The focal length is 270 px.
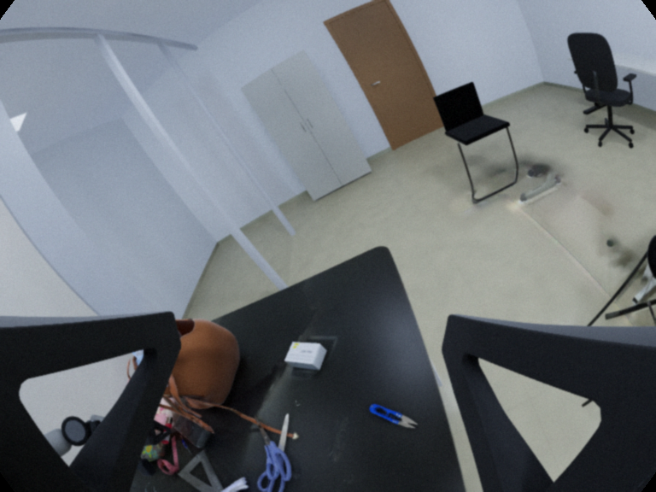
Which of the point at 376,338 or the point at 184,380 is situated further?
the point at 376,338

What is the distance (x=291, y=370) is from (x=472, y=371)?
2.010 ft

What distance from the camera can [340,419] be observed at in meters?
0.450

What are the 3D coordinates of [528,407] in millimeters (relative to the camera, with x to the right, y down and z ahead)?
(910, 736, 859)

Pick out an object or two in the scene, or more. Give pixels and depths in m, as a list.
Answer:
- translucent grey set square [210, 471]: 0.449 m
- blue thread snips [374, 407]: 0.432 m
- brown leather tote bag [219, 356]: 0.569 m
- periwinkle blue handled scissors [278, 466]: 0.396 m

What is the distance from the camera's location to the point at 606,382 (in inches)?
0.84

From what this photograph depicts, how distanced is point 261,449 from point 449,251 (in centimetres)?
178.5

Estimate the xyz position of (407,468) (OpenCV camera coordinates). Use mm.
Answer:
(125, 352, 322)

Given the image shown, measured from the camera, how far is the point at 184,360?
467 mm

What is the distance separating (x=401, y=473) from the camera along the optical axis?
31.9 cm

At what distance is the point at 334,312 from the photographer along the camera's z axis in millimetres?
686

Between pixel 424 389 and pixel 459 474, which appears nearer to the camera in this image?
pixel 459 474

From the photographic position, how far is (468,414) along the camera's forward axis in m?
0.059

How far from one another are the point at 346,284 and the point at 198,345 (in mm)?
414

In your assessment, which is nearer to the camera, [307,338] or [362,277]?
[307,338]

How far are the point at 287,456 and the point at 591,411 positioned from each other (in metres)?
1.291

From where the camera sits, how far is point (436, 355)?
1.346m

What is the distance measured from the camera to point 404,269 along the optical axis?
78.02 inches
